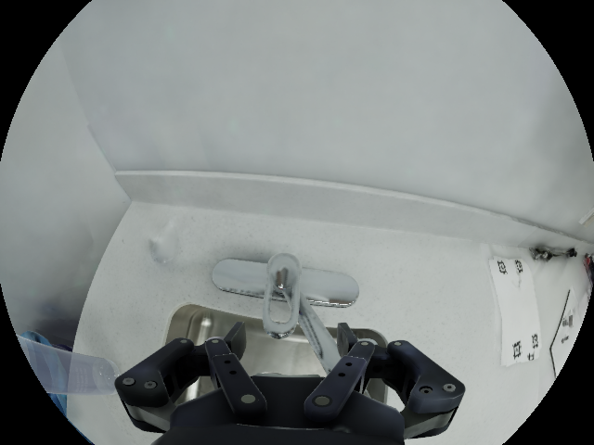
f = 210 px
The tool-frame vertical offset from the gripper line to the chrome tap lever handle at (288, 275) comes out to 3.3 centimeters up.
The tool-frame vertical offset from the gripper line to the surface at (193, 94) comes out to 27.4 centimeters up.
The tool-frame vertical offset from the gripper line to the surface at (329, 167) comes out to 19.1 centimeters up.
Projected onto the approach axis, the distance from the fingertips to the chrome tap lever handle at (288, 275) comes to 9.3 centimeters.
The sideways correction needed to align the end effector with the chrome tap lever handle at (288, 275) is 0.7 centimeters to the left.
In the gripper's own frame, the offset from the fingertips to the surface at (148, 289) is 27.9 centimeters to the left, 2.4 centimeters down and 16.9 centimeters forward.
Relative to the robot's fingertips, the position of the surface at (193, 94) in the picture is higher.
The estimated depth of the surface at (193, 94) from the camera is 22.9 centimeters.
